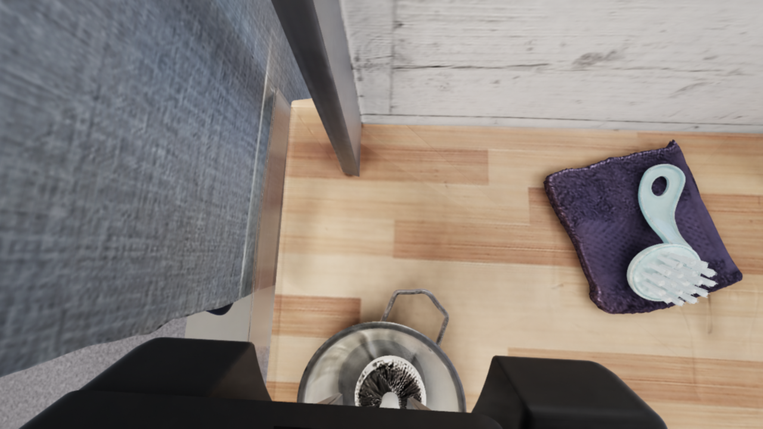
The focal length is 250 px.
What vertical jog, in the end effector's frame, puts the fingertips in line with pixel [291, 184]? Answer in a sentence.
Viewed through the wrist-mounted camera, pixel [291, 184] is displaced vertically from the gripper's boresight by 10.5 cm up.
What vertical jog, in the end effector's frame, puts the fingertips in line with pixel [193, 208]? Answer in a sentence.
Viewed through the wrist-mounted camera, pixel [193, 208] is displaced vertically from the gripper's boresight by 9.9 cm up.
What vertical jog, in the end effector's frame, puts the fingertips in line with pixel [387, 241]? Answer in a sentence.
Viewed through the wrist-mounted camera, pixel [387, 241] is displaced vertically from the gripper's boresight by 6.3 cm up.
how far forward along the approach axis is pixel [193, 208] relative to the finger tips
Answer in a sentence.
The forward distance from the fingertips along the approach axis to pixel [193, 208] is 2.5 cm.
